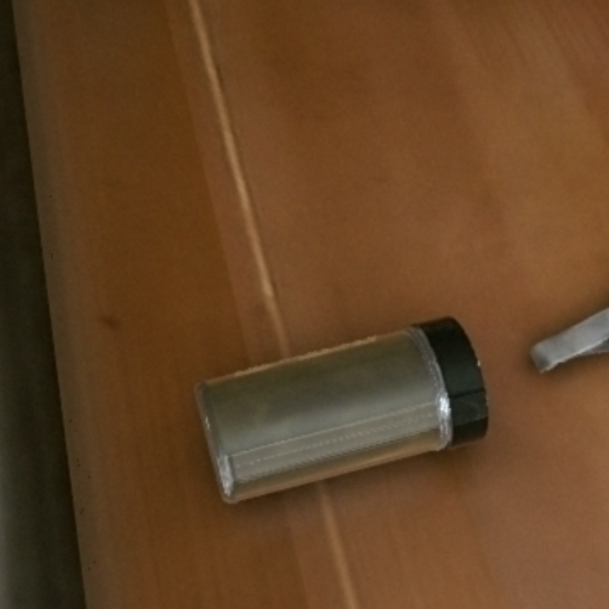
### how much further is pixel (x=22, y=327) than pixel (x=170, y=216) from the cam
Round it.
3 inches

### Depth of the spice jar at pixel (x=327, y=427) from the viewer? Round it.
11 inches

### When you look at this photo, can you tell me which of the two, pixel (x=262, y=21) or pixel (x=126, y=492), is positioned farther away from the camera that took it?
pixel (x=262, y=21)

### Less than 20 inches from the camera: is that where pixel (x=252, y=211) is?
yes

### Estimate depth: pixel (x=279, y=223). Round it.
15 inches

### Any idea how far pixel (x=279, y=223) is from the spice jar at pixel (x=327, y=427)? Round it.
5 inches

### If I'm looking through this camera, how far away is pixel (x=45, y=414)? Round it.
18 inches

